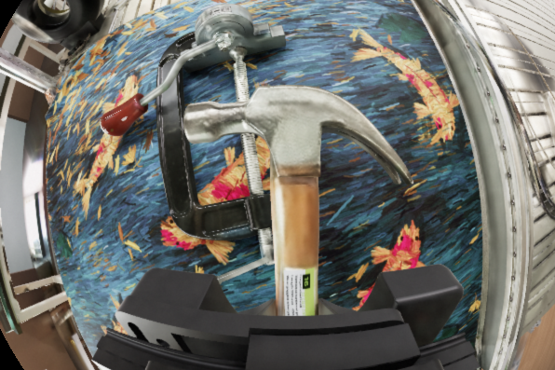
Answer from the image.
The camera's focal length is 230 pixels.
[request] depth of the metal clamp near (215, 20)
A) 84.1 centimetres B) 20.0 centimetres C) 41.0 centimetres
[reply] B)
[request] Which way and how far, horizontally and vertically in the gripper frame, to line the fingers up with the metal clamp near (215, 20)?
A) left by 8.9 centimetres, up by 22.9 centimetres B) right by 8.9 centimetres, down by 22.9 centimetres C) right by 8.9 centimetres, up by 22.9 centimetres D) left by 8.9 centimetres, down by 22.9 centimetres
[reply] A)
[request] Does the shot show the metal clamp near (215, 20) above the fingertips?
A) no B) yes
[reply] B)
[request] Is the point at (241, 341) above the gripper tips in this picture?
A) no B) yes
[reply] A)
